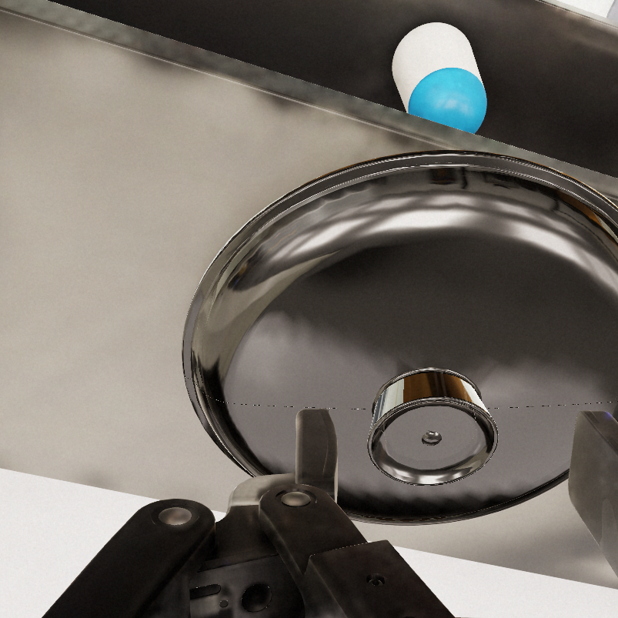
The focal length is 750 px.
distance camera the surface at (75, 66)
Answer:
About 15.1 cm.
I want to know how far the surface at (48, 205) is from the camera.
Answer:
About 17.0 cm.
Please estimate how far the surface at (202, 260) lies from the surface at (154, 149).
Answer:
About 3.0 cm.
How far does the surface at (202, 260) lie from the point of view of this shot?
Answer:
About 17.9 cm.
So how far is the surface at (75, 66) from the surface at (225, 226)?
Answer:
About 4.6 cm.
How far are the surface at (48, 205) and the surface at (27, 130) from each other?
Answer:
About 1.8 cm.
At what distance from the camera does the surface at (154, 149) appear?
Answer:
About 16.2 cm.
